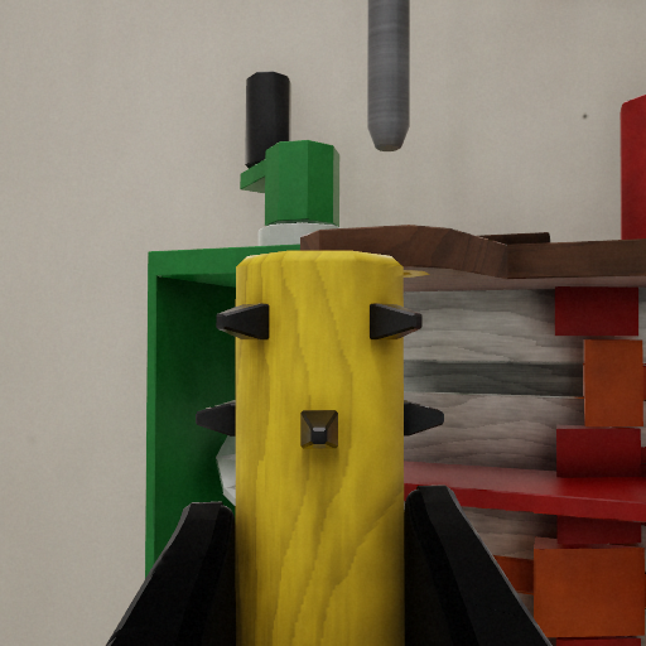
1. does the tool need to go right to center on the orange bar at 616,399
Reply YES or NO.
YES
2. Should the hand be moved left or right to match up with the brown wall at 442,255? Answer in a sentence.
From the hand's current position, the brown wall at 442,255 is to the right.
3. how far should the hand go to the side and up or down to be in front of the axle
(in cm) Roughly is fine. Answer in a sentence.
To center the axle on the tool axis, the gripper moves 1 cm right and 6 cm up.
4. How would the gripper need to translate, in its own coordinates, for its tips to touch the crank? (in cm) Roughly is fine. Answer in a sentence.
I can touch the crank with my fingertips by moving 1 cm left, 2 cm up and 13 cm forward.
